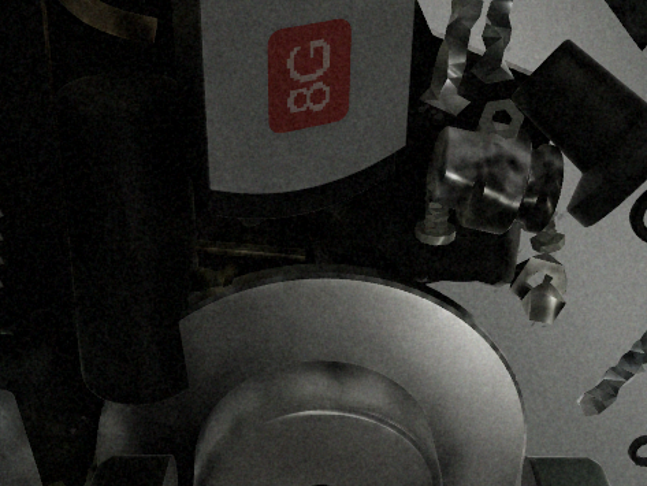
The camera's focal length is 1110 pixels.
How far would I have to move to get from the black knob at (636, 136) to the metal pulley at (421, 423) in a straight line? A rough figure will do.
0.03 metres
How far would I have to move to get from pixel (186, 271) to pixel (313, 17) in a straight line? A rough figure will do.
0.03 metres
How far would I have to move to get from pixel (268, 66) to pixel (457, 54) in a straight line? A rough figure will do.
0.02 metres
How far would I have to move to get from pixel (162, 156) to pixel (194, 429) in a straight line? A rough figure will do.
0.03 metres
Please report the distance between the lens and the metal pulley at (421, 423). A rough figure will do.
0.11 metres
